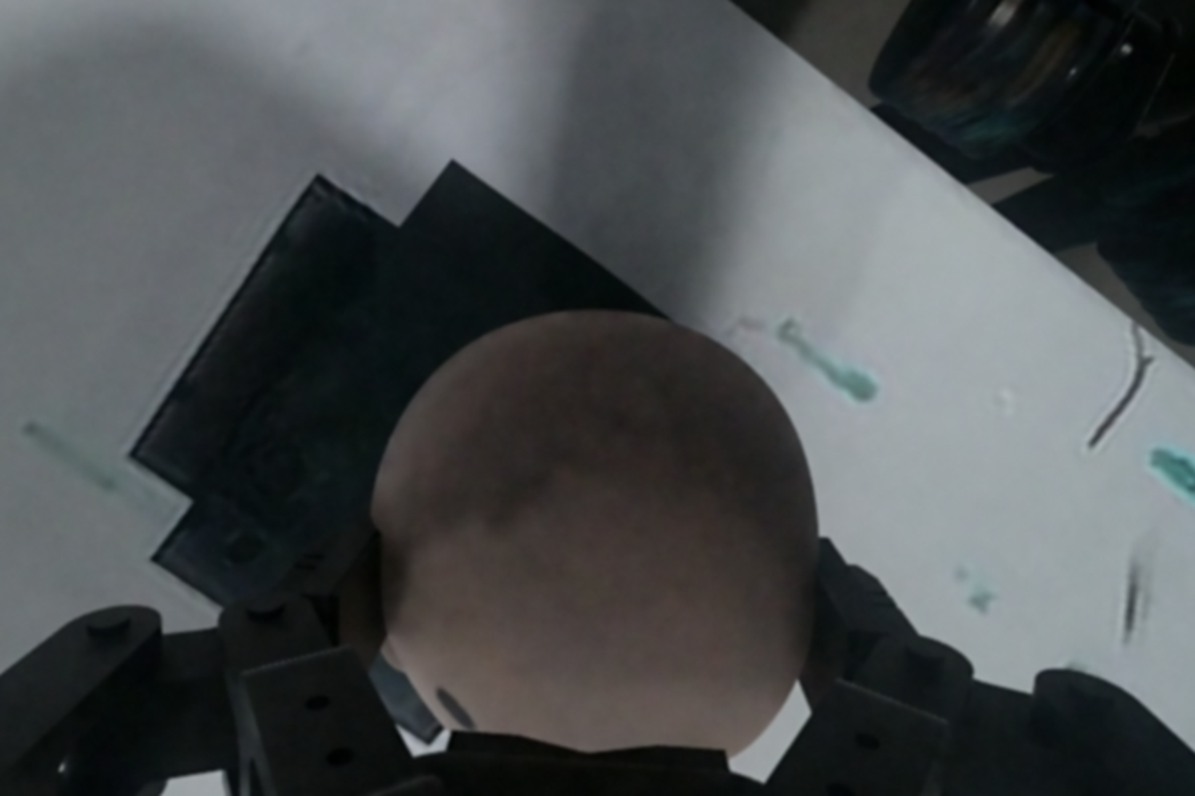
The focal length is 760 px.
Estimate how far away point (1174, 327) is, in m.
0.460
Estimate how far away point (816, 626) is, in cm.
12.5
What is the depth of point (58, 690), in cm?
8.6
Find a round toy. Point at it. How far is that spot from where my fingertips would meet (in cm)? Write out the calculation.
Where the fingertips would meet: pixel (592, 563), depth ~ 15.1 cm
Round toy: pixel (534, 563), depth ~ 11.7 cm
Forward = object depth - fingertip depth = 11.7 - 15.1 = -3.4 cm
Right of the fingertips ~ -1.0 cm
Down from the fingertips ~ -1.0 cm
Straight-line distance = sqrt(forward**2 + right**2 + down**2) = sqrt((-3.4)**2 + (-1.0)**2 + (-1.0)**2) = 3.7 cm
